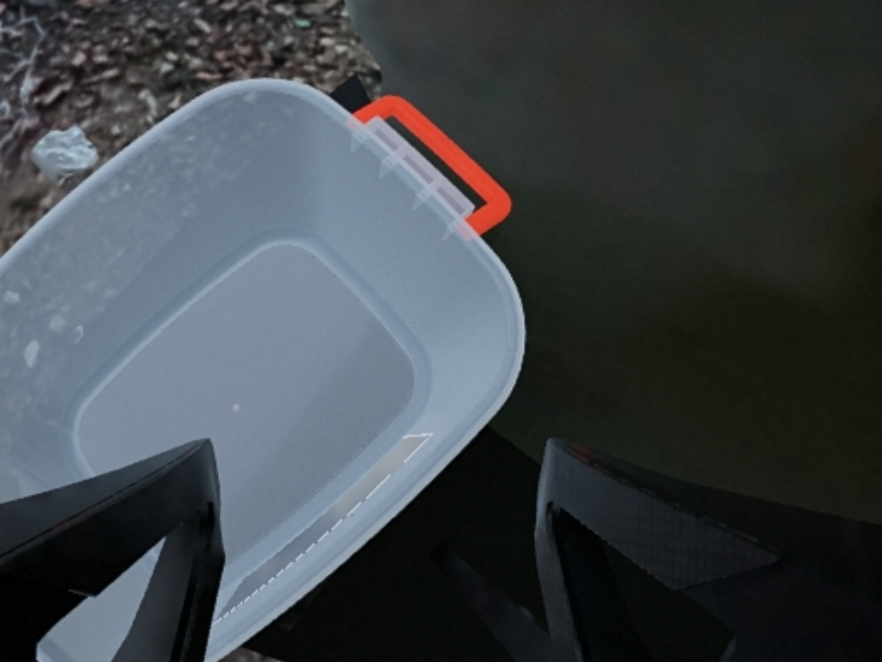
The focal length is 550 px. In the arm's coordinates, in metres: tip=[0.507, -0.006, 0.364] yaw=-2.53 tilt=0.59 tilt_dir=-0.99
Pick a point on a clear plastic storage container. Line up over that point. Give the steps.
Clear plastic storage container: pixel (286, 318)
Going straight down, the gripper lands at: (355, 461)
Offset right in the picture ≈ -0.053 m
Offset up in the picture ≈ 0.107 m
Picture right, in the arm's axes = (cos(yaw), sin(yaw)) = (cos(-2.53), sin(-2.53)) = (-0.819, -0.574)
Picture up, in the arm's axes = (-sin(yaw), cos(yaw)) = (0.574, -0.819)
Move = offset right × picture right + offset up × picture up = -0.053 × (-0.819, -0.574) + 0.107 × (0.574, -0.819) = (0.105, -0.057) m
Goal = tip + move = (0.507, -0.006) + (0.105, -0.057) = (0.612, -0.063) m
Length of the move = √(0.105² + (-0.057)²) = 0.119 m
Lined up before moving (within 0.02 m)? 0.119 ≥ 0.02, so no
